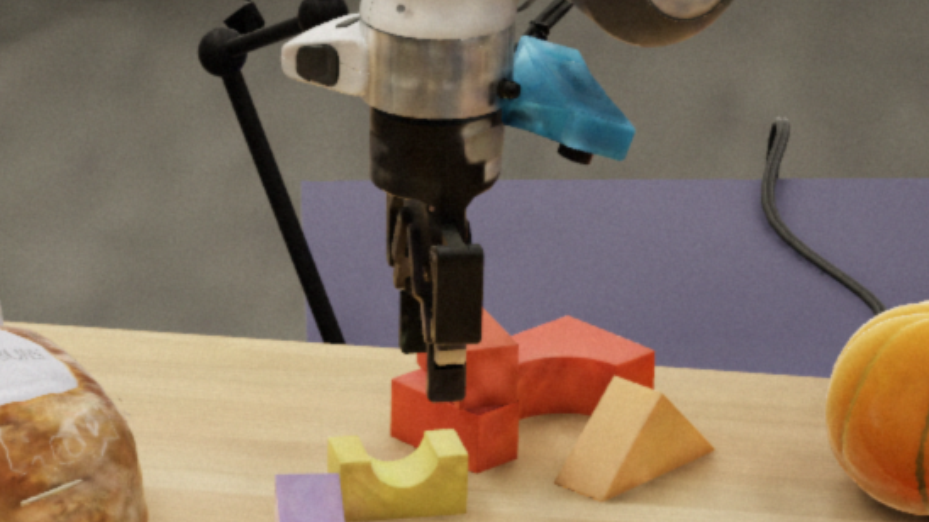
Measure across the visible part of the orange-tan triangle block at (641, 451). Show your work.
Physical span ≈ 6.5 cm
Edge pixels: (617, 496), (670, 401)
Apparent span = √((670 - 617)² + (496 - 401)²) = 109 px
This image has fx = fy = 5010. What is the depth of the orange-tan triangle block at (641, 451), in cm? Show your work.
Distance from the camera = focal length · physical span / apparent span = 5010 · 6.5 / 109 = 298.8 cm
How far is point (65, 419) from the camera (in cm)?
278.6
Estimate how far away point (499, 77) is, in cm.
277.4
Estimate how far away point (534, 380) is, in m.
3.010
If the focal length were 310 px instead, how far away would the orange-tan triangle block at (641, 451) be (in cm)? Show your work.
Distance from the camera = focal length · physical span / apparent span = 310 · 6.5 / 109 = 18.5 cm
